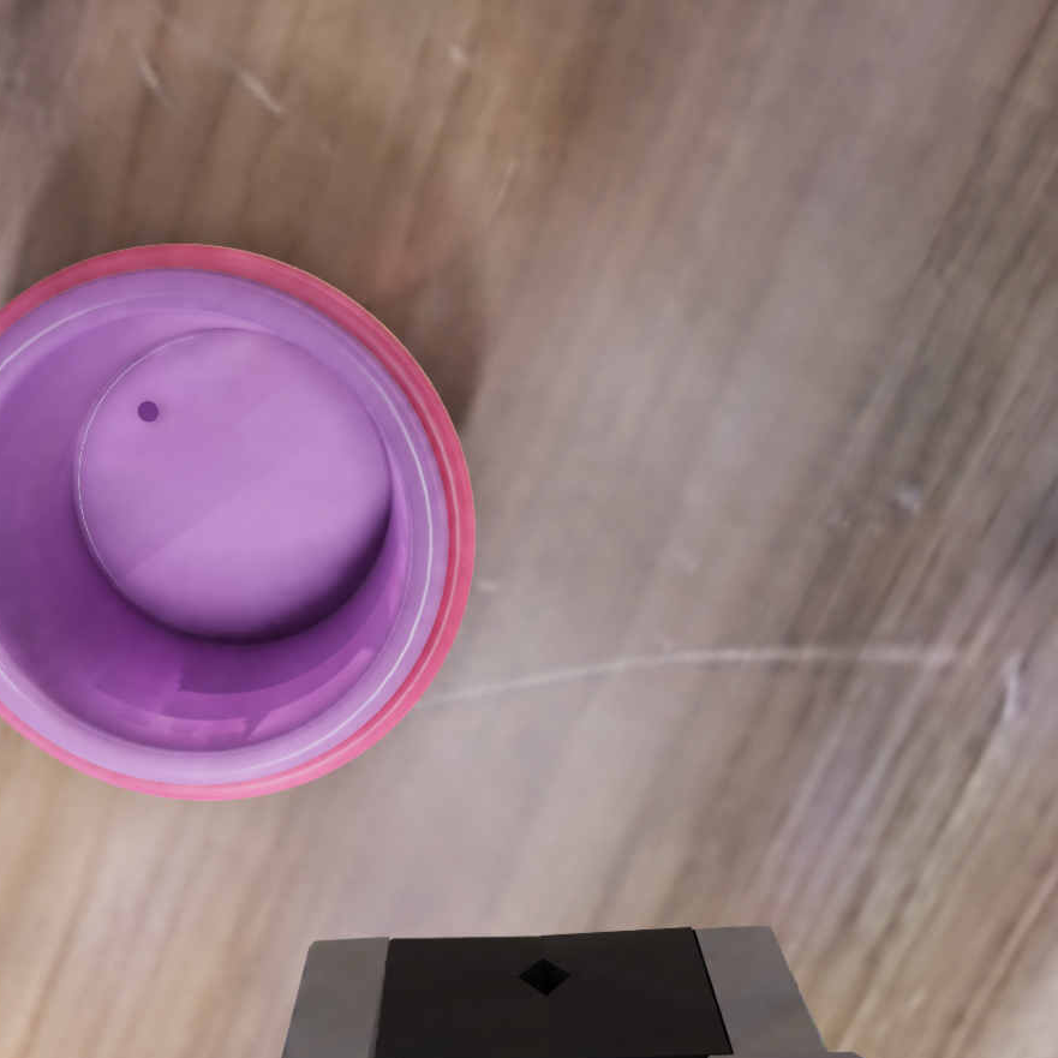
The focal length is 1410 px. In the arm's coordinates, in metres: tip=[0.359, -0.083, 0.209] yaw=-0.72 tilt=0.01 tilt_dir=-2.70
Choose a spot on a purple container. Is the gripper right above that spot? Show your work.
Purple container: at (136, 518)
Spot straight below the gripper: (511, 578)
Offset right in the image ≈ -0.053 m
Offset up in the image ≈ 0.013 m
Image right, in the arm's axes = (cos(yaw), sin(yaw)) = (cos(-0.72), sin(-0.72)) = (0.752, -0.659)
Image up, in the arm's axes = (-sin(yaw), cos(yaw)) = (0.659, 0.752)
Move = offset right × image right + offset up × image up = -0.053 × (0.752, -0.659) + 0.013 × (0.659, 0.752) = (-0.031, 0.045) m
Goal = tip + move = (0.359, -0.083) + (-0.031, 0.045) = (0.328, -0.038) m
Distance to move = √((-0.031)² + 0.045²) = 0.055 m
Lined up (within 0.02 m)? 0.055 ≥ 0.02, so no
